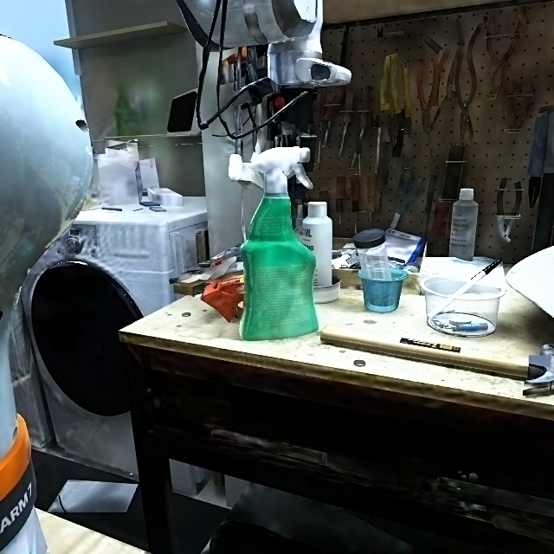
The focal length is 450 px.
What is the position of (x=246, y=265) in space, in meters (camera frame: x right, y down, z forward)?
(-0.042, -0.016, 0.626)

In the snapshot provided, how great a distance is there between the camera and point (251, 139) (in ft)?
3.991

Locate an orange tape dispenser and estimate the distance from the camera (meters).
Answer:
(218, 298), 0.709 meters

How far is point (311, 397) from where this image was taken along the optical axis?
0.599 metres

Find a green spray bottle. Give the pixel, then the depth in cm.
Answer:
[290, 300], 64.3 cm

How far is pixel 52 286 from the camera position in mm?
1555

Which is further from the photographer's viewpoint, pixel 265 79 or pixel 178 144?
pixel 178 144

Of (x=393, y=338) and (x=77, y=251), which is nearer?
(x=393, y=338)

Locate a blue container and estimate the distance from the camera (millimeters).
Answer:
(380,291), 729 millimeters

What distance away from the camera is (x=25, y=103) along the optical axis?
7.30 inches

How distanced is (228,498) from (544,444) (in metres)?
1.338

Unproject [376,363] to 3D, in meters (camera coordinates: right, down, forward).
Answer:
(0.127, 0.109, 0.577)

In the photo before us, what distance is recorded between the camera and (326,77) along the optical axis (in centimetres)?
68.1

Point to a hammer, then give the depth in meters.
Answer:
(541,365), 0.514 meters

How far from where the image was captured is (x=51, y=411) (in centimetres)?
184.4

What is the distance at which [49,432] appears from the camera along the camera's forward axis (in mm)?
1991

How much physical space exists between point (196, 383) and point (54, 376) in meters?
1.218

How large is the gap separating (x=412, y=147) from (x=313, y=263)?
21.75 inches

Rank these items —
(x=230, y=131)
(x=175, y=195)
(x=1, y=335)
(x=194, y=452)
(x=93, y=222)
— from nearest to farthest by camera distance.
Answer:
(x=1, y=335), (x=194, y=452), (x=230, y=131), (x=93, y=222), (x=175, y=195)

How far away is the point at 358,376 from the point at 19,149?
461 millimetres

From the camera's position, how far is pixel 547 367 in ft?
1.671
